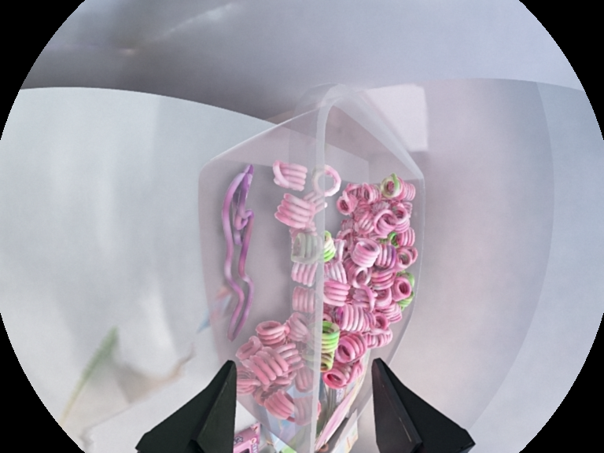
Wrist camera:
In this image, the pink coiled toy seen at (x=379, y=318) sits on the gripper's right.
Compared with the jaws, point (x=208, y=326) is off to the left.
The separation between the fingertips and point (x=122, y=160) measures 206 millimeters.
To center on point (x=193, y=340), the arm must translate left.
